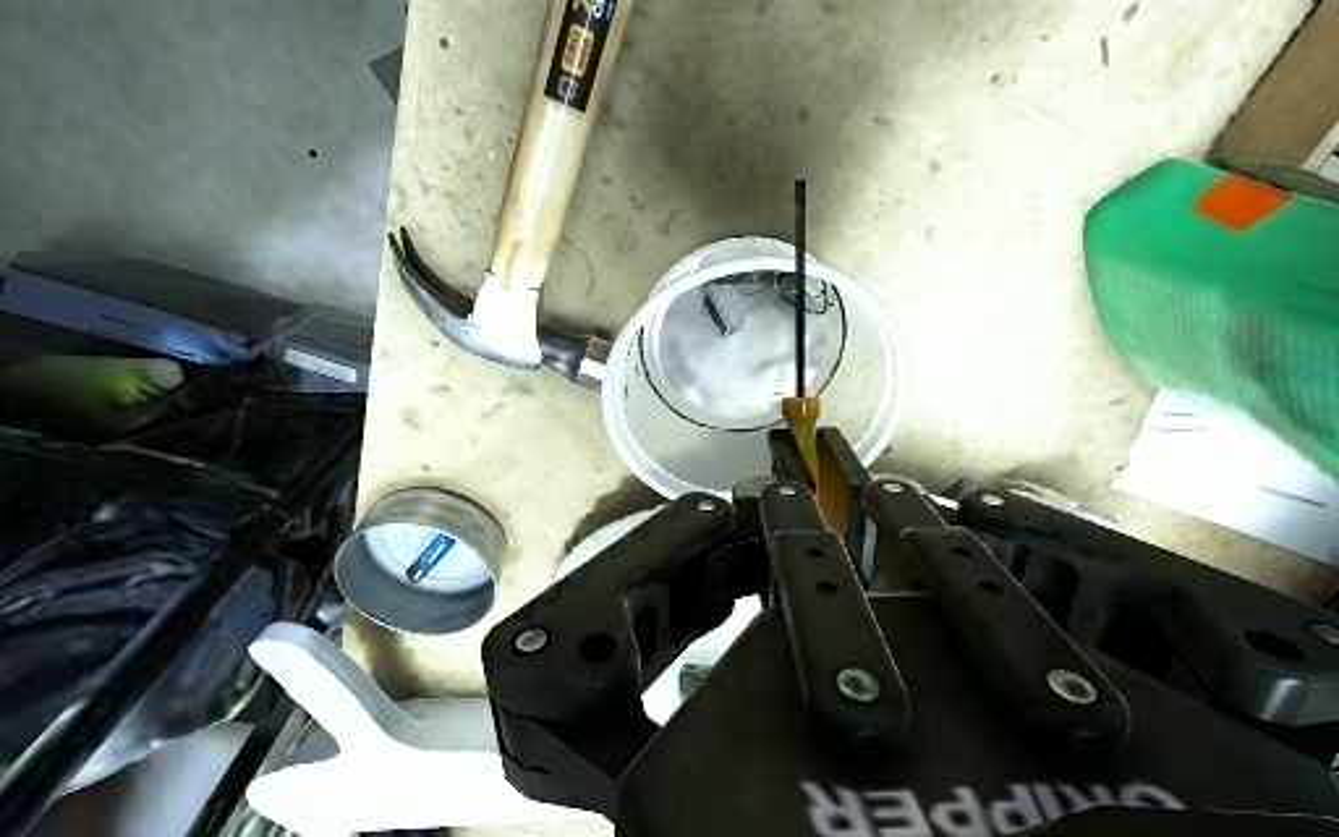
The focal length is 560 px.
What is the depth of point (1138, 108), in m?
0.22
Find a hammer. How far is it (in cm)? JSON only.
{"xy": [540, 155], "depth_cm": 20.9}
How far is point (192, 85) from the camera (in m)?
0.98
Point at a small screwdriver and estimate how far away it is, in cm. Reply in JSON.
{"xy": [798, 417], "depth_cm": 15.9}
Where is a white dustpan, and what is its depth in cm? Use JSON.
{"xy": [367, 744], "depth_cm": 43.4}
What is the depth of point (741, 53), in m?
0.21
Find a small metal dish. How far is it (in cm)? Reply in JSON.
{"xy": [375, 547], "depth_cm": 33.1}
